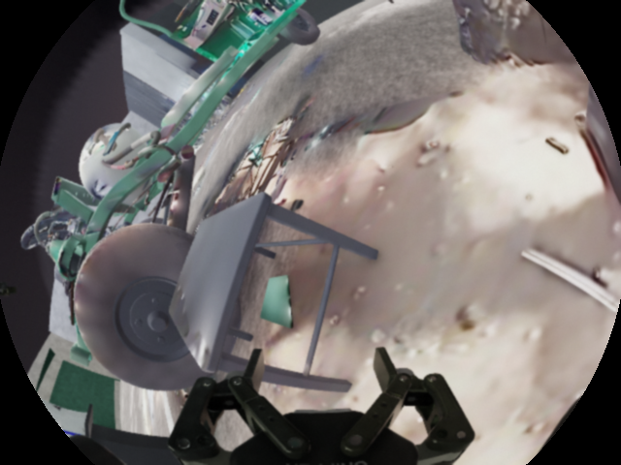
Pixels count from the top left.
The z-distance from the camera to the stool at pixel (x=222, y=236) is 252 millimeters.
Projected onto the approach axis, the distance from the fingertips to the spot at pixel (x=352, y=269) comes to 191 millimeters.
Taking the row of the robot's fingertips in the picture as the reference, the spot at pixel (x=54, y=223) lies above it.
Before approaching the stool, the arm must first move 114 millimeters left and 85 millimeters up.
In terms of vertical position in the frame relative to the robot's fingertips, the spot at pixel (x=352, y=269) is further up.
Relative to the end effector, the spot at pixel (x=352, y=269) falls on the right.
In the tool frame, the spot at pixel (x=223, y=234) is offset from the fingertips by 113 millimeters left, 87 millimeters up and 97 millimeters forward.
